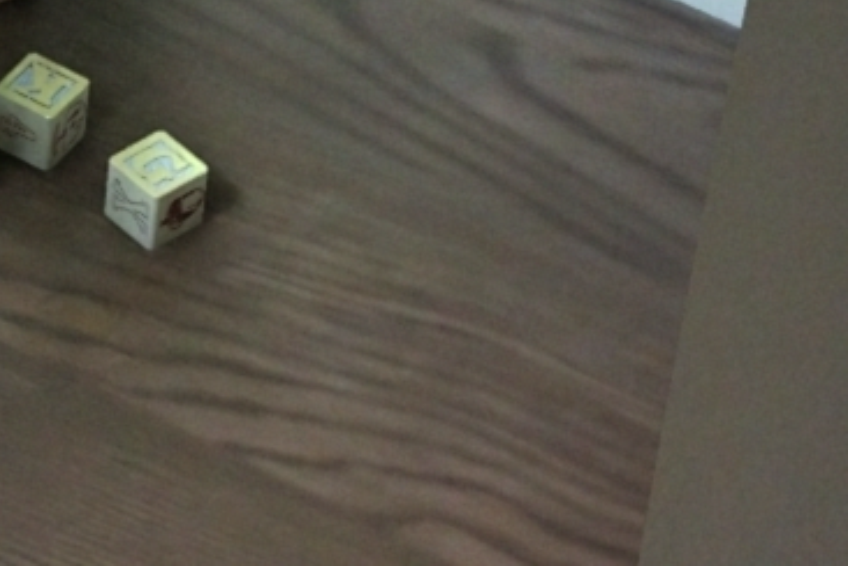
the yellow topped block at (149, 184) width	0.05 meters
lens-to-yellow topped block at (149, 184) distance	2.36 meters
